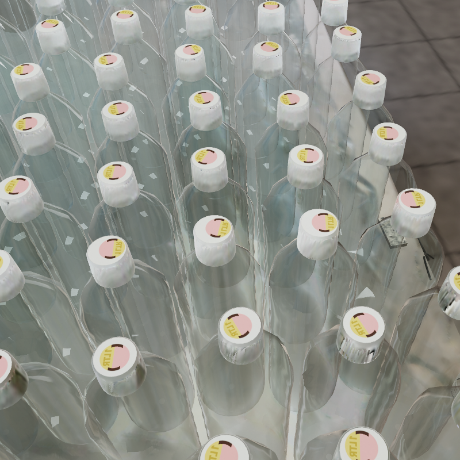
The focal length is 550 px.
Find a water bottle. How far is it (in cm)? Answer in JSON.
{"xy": [259, 387], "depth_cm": 35.6}
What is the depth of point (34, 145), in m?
0.458
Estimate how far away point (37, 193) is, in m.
0.420
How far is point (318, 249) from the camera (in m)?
0.379
